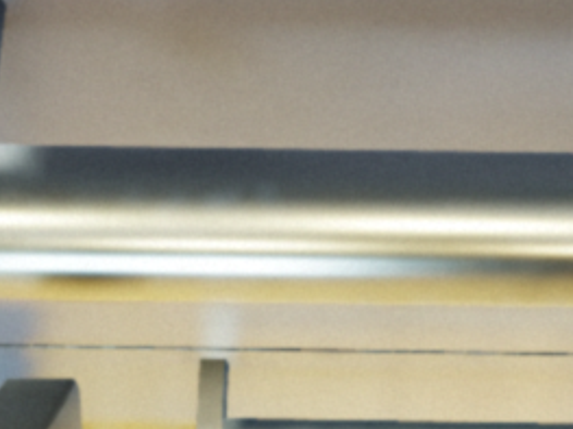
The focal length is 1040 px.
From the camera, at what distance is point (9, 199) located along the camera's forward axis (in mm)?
101

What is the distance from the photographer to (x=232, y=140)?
0.167 m

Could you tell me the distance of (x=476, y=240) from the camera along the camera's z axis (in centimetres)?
9.9

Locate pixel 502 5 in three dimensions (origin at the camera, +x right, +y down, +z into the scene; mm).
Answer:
(25, -24, 120)

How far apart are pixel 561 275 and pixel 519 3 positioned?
36 millimetres

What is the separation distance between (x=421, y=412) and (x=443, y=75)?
1.588 ft

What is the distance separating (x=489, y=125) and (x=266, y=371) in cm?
29.4

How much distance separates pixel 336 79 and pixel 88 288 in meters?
0.053

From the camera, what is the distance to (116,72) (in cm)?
14.2

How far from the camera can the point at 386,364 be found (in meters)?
0.411

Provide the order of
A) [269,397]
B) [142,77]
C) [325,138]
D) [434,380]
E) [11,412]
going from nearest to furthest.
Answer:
[11,412] < [142,77] < [325,138] < [434,380] < [269,397]

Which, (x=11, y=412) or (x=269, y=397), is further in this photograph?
(x=269, y=397)

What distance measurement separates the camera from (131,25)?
128 mm

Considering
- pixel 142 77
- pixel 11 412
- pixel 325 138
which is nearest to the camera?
pixel 11 412

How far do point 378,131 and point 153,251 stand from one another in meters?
0.068

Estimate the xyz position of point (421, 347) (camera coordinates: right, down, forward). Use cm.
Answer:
(4.8, 4.7, 37.0)

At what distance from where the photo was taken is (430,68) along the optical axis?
0.138 metres

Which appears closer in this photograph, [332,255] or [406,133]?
[332,255]

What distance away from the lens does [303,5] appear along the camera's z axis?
0.398ft

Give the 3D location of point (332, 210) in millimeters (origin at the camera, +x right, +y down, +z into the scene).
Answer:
(4, 0, 99)

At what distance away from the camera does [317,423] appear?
1.309 ft

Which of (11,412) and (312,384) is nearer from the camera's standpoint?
(11,412)
